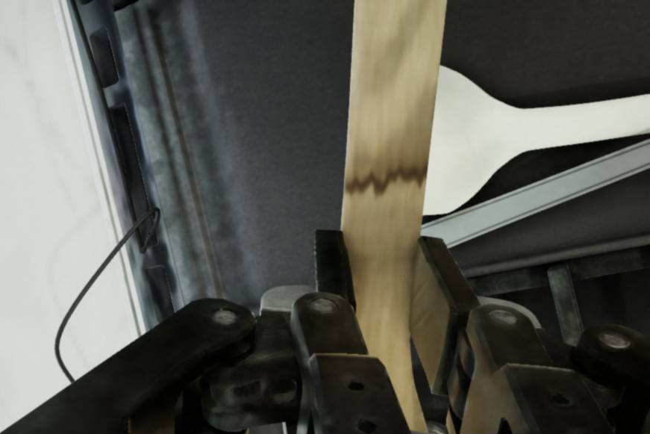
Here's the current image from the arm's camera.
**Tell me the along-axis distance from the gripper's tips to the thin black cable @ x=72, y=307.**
Close to 10 in.

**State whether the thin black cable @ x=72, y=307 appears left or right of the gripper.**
For the thin black cable @ x=72, y=307, it's left.

